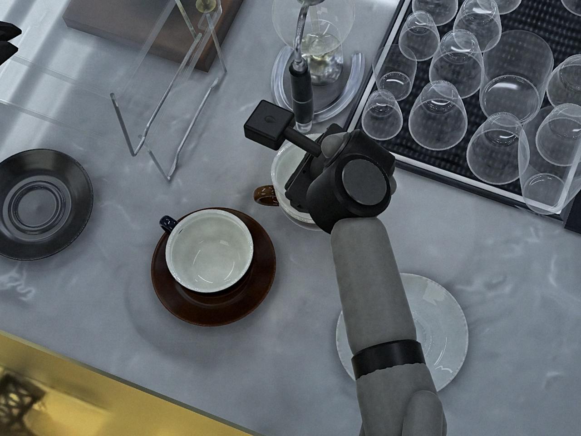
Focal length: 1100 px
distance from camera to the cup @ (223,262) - 1.4 metres
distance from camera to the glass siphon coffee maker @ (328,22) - 1.3 metres
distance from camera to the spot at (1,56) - 1.0 metres
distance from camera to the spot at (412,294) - 1.3 metres
